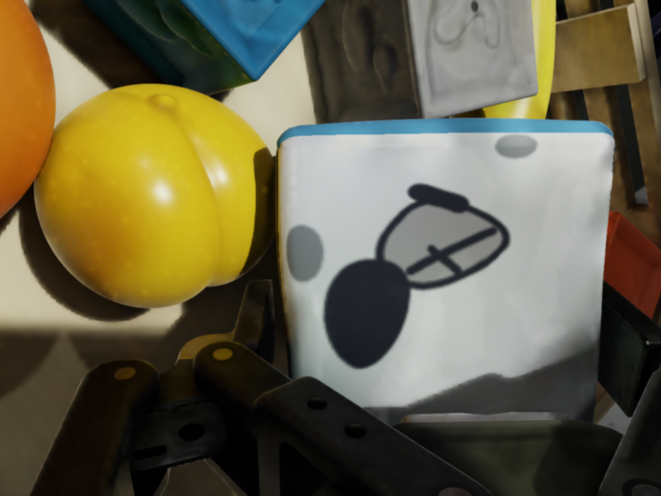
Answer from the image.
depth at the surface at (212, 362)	109 millimetres.
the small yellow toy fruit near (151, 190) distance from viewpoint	117 millimetres.
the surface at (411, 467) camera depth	77 millimetres.
